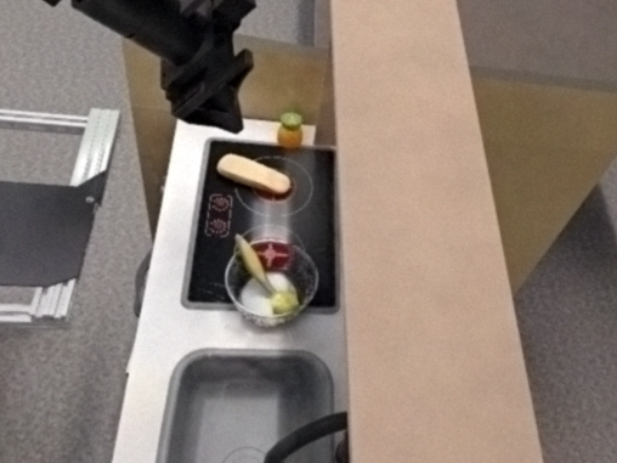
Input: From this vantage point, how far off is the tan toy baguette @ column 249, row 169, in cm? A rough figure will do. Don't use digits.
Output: ninety-four centimetres
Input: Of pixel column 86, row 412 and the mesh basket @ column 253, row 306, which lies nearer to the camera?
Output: the mesh basket @ column 253, row 306
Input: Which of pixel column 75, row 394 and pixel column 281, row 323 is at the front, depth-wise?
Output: pixel column 281, row 323
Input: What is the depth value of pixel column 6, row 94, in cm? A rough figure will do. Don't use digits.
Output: one hundred ninety-two centimetres
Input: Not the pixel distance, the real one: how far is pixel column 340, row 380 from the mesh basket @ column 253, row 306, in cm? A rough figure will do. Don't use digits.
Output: fourteen centimetres
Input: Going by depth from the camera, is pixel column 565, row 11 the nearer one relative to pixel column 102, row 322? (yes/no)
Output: yes
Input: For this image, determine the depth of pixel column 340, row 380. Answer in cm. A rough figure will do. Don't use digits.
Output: eighty-one centimetres
